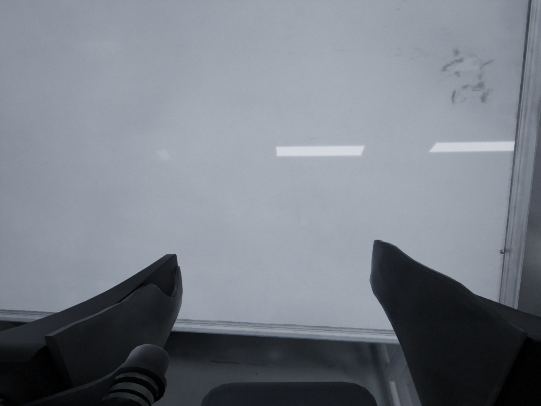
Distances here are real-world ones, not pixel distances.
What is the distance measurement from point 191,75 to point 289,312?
0.33 m

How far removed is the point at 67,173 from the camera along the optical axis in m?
0.34

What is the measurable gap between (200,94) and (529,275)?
4.995 feet

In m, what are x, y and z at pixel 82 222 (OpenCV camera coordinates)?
(-0.264, 0.028, 0.348)

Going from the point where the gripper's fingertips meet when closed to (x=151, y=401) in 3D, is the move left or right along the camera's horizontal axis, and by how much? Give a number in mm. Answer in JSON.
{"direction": "left", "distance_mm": 22}

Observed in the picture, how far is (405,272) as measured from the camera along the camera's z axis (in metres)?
0.10

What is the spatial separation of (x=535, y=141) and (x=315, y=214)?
24.7 cm

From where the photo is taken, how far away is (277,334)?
13.05 inches

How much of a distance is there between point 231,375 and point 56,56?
0.98m

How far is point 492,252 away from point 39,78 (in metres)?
0.61

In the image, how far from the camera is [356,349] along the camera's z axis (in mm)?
909

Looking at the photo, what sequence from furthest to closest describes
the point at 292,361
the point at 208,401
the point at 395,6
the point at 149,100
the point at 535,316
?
the point at 292,361 > the point at 149,100 > the point at 395,6 > the point at 535,316 > the point at 208,401

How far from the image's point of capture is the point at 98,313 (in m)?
0.07

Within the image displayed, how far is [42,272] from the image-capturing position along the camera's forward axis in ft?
1.20

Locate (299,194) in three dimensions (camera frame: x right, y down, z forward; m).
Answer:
(0.036, -0.010, 0.308)

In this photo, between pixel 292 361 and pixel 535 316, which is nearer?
pixel 535 316

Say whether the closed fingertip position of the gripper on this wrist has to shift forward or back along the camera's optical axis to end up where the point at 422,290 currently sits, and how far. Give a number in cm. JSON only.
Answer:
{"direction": "back", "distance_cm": 4.0}

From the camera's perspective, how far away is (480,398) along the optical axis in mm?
61

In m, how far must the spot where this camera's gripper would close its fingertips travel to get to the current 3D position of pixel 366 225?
0.21

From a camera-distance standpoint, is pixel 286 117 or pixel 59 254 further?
pixel 59 254

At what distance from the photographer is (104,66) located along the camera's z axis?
317 millimetres

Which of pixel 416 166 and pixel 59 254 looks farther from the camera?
pixel 59 254

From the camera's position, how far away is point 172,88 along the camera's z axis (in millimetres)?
311

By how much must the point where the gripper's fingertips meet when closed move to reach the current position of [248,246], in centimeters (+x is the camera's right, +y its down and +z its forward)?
(-3.2, 2.4, 19.9)

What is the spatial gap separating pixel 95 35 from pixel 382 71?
13.99 inches

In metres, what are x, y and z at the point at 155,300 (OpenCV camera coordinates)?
(-0.045, 0.038, 0.097)

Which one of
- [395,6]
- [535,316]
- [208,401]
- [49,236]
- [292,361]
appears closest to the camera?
[208,401]
